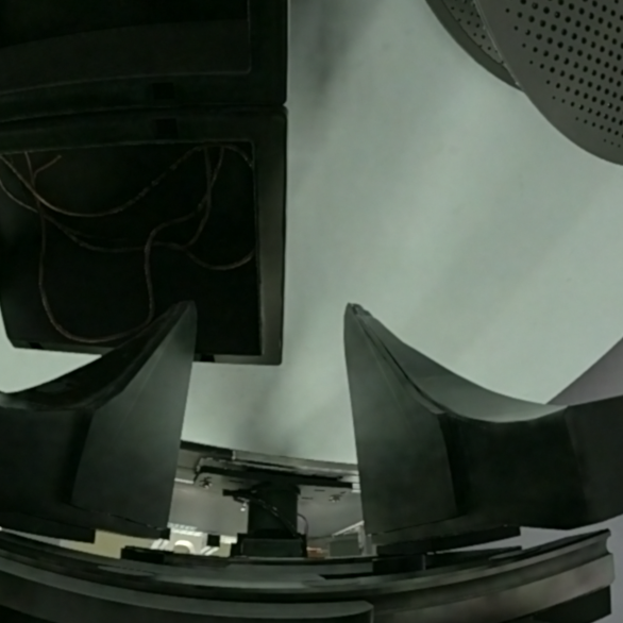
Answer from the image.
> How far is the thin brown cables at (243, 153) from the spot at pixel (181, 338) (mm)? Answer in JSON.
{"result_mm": 98}
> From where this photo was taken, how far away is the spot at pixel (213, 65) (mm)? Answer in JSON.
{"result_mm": 103}
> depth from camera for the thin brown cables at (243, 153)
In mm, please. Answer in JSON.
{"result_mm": 182}
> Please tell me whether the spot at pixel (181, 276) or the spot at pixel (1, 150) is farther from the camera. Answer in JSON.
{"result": "spot at pixel (181, 276)"}
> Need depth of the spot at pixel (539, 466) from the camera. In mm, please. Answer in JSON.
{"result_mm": 41}
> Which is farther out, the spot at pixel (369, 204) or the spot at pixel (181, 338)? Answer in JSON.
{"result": "spot at pixel (369, 204)"}
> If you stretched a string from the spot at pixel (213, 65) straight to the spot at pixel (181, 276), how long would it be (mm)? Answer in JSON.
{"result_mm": 131}
